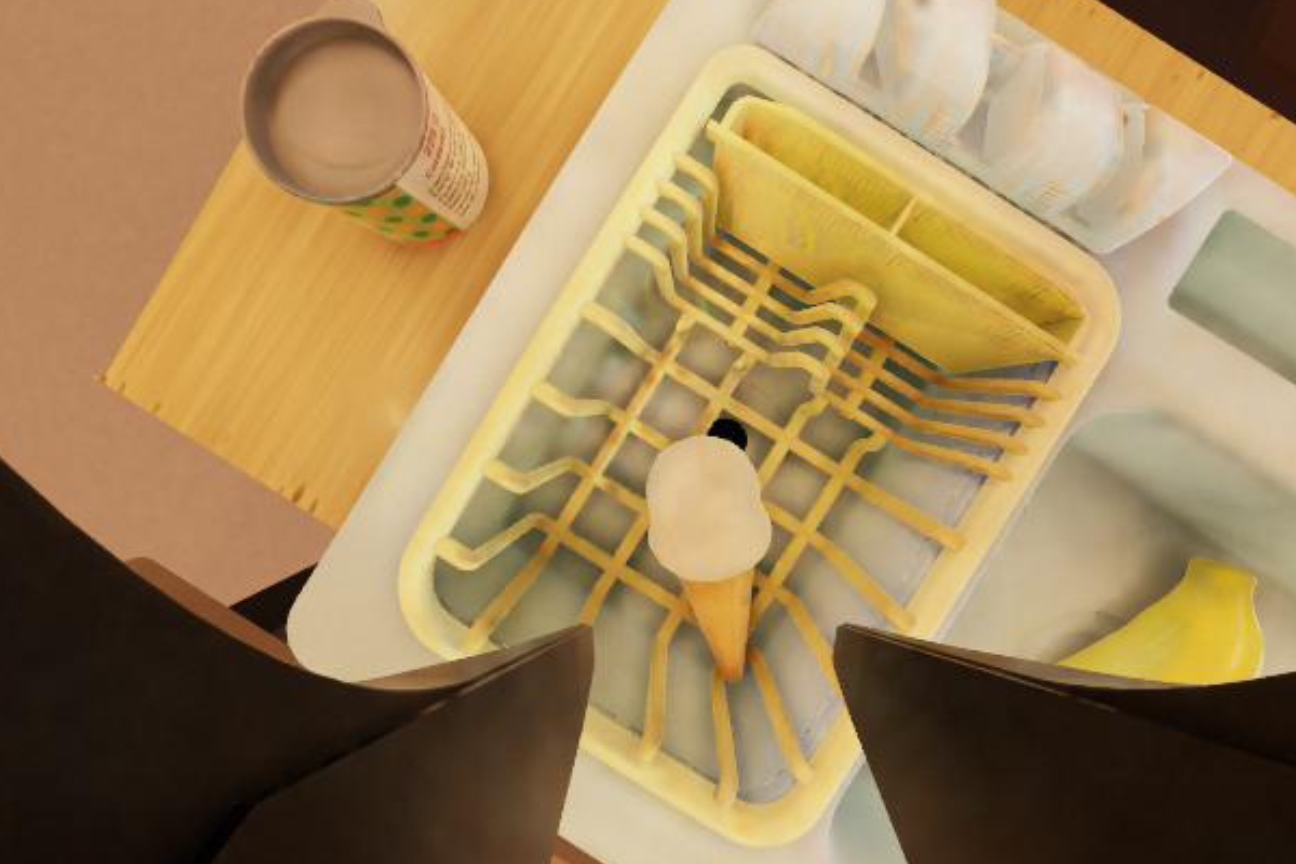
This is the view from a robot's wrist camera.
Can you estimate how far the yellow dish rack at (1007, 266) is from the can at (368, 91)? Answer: 21.5 centimeters.
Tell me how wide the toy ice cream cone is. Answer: 3.2 centimeters.
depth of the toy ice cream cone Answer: 14.2 centimeters.
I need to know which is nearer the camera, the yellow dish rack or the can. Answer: The yellow dish rack.
